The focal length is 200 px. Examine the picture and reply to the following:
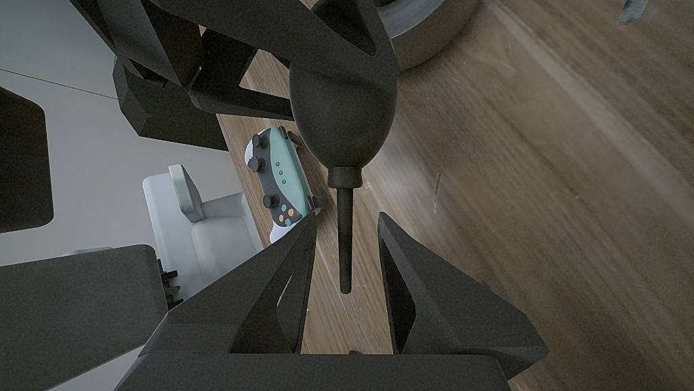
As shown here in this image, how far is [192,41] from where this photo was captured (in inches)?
3.15

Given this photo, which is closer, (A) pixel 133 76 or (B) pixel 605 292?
(B) pixel 605 292

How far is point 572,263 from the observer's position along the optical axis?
0.499ft

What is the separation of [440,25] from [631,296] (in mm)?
241

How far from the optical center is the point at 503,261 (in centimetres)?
17.3

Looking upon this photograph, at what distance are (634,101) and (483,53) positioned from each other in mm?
104

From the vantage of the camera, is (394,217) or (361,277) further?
(361,277)

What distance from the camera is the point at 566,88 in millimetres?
152

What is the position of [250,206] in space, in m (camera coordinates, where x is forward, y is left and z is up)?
(0.350, 0.167, -0.018)

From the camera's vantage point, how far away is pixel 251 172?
34.7cm

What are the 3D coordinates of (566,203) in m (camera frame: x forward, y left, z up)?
(0.153, -0.166, -0.006)

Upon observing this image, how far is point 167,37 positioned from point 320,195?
215 millimetres

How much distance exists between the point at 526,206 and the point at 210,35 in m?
0.238

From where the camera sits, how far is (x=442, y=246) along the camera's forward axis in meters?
0.197

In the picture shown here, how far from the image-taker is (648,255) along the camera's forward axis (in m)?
0.134

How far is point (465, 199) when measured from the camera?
0.612 feet

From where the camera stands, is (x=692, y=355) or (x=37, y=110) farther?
(x=692, y=355)
